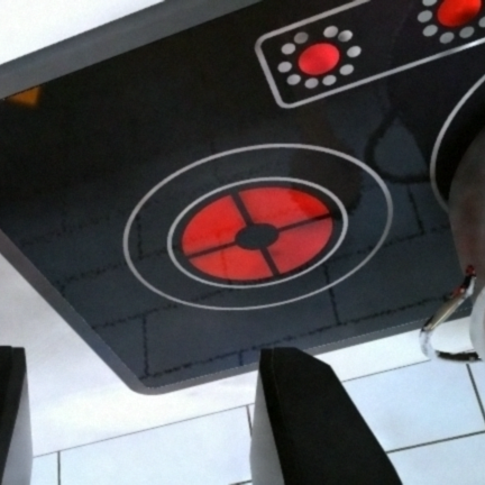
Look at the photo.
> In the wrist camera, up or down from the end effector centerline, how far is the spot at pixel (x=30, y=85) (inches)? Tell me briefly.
A correction of 0.9 inches up.
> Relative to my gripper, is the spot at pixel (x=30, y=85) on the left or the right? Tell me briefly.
From what I can see, left.
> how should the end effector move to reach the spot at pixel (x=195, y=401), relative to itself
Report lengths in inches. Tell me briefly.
You'd move 1.1 inches right, 6.2 inches down and 7.4 inches forward.
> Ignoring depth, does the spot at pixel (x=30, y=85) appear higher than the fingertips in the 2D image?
Yes.
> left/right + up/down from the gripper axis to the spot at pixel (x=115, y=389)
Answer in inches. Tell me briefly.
Go 0.3 inches left and 5.7 inches down.
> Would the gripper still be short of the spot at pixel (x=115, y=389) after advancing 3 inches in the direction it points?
Yes.
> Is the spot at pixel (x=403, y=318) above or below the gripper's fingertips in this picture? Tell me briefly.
In the picture, the spot at pixel (x=403, y=318) is above the gripper's fingertips.
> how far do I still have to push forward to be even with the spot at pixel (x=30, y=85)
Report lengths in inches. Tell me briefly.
4.0 inches in the pointing direction.
